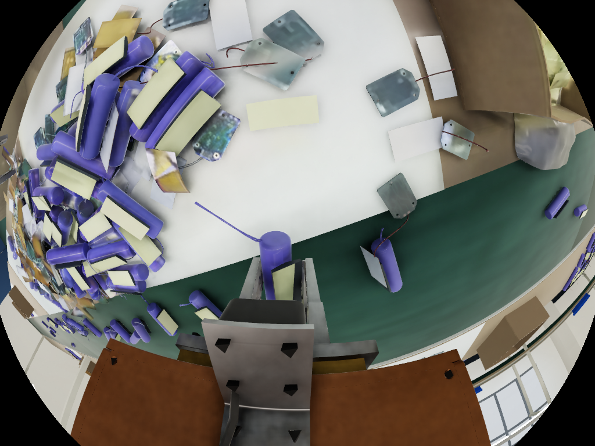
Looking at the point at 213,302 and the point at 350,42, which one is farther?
the point at 213,302

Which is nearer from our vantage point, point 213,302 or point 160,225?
point 160,225

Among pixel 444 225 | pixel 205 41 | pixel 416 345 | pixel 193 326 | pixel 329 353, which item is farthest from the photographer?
pixel 416 345

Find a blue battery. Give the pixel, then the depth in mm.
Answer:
(272,254), 113 mm

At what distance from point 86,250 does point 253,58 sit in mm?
243

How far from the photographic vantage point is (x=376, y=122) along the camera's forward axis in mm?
128

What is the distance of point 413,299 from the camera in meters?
0.240

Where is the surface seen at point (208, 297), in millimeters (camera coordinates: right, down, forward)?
(-107, 89, 232)

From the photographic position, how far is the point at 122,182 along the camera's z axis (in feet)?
0.475

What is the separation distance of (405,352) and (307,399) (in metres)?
0.421

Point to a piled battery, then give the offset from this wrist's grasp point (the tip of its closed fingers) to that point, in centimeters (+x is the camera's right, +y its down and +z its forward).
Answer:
(65, 216), offset (-22.1, -3.6, -1.8)

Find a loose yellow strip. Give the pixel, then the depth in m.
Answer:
[269,116], 0.125 m

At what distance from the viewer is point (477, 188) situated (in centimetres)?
15.7

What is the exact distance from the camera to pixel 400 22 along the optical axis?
8.7cm

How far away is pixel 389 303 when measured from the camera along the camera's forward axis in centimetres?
24.1

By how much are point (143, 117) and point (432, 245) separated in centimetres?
26.8

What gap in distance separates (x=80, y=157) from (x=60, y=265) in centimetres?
14.8

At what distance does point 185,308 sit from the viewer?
24.8cm

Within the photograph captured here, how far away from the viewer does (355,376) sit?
60mm

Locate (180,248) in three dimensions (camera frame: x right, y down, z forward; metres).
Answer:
(-0.112, 0.024, 0.184)
